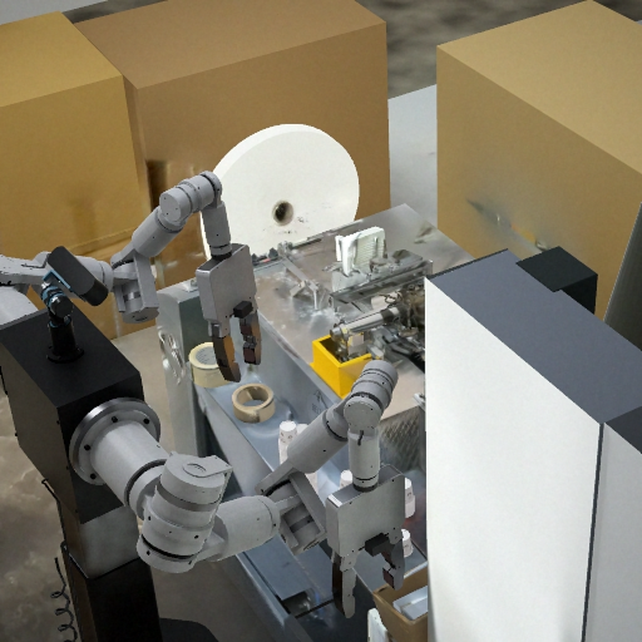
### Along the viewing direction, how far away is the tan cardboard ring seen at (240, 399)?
337 cm

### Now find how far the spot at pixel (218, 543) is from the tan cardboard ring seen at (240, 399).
98 cm

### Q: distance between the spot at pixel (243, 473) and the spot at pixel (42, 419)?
130 cm

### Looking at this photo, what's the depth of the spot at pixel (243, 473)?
379 cm

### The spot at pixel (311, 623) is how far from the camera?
352 cm

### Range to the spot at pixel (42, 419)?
255 cm

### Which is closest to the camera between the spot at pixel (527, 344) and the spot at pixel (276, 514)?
the spot at pixel (527, 344)

